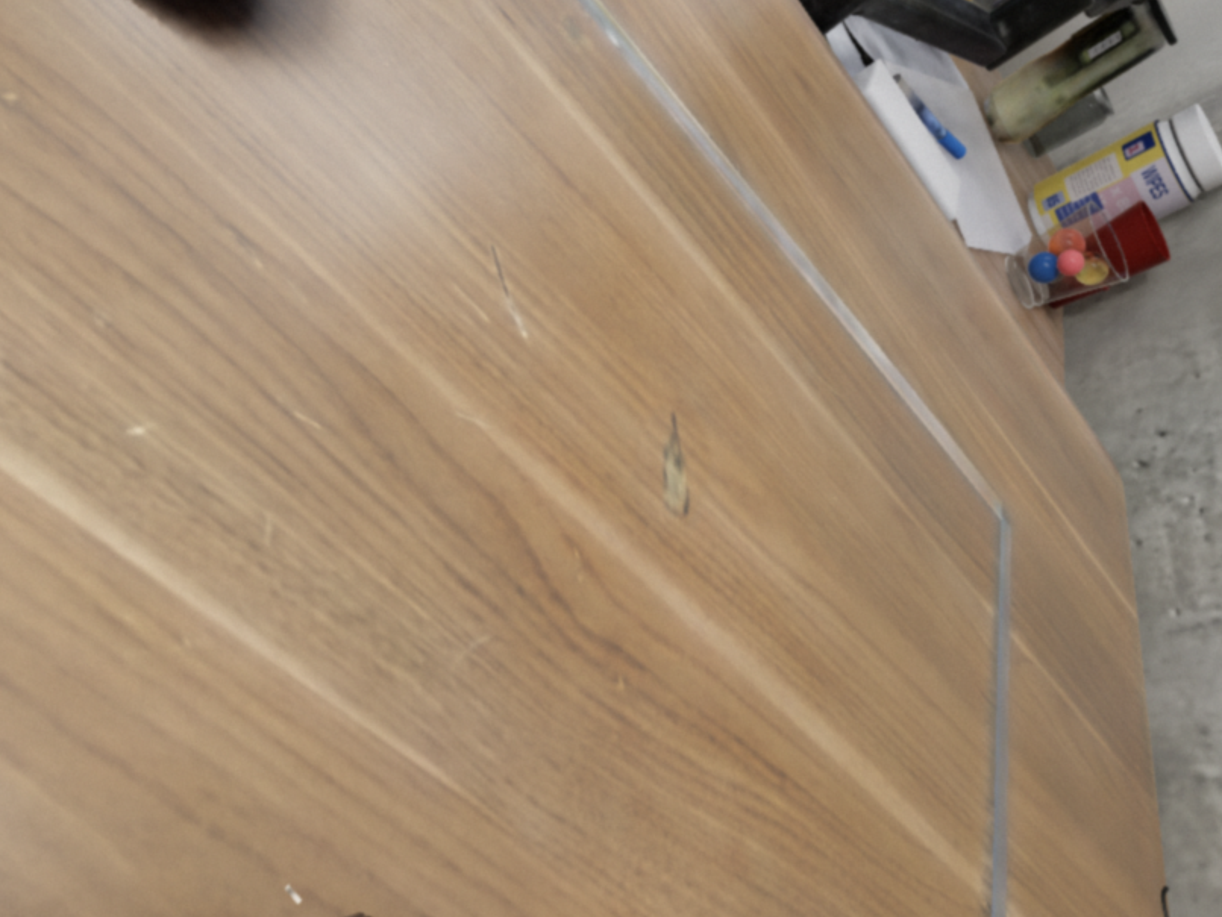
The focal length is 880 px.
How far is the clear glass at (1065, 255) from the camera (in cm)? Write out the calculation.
Actual size ≈ 13.3 cm
Opposite edges: (1006, 275), (1117, 238)
Size in the image = √((1117 − 1006)² + (275 − 238)²) = 117 px
Distance from the camera = focal length × actual size ÷ size in the image = 880 × 13.3 ÷ 117 = 100.0 cm
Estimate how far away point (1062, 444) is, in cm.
76.0
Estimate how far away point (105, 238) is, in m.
0.23
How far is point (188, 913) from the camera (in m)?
0.20
